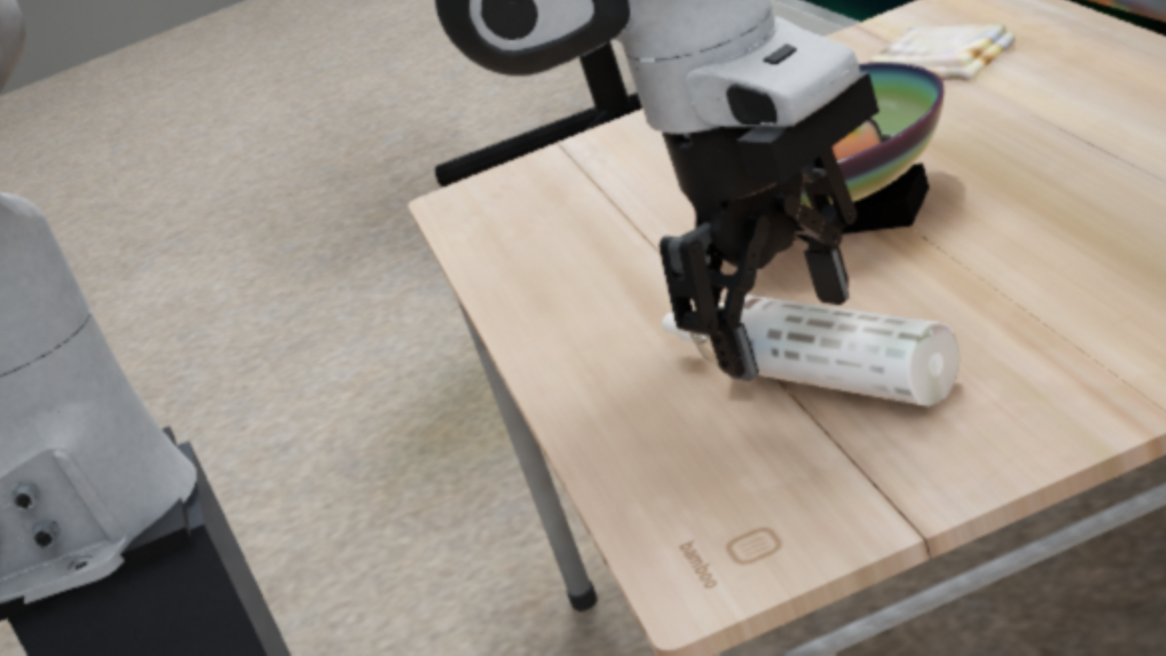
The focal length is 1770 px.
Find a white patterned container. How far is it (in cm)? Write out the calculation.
Pixel: (878, 348)
Edges: (843, 391), (854, 311)
Size in pixels = sqrt((854 - 843)^2 + (391 - 311)^2) = 81 px
Actual size: about 4.8 cm
Distance = focal length * actual size / size in pixels = 1770 * 4.8 / 81 = 104.9 cm
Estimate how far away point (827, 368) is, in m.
1.053
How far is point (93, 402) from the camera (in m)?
1.163
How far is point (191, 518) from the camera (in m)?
1.198
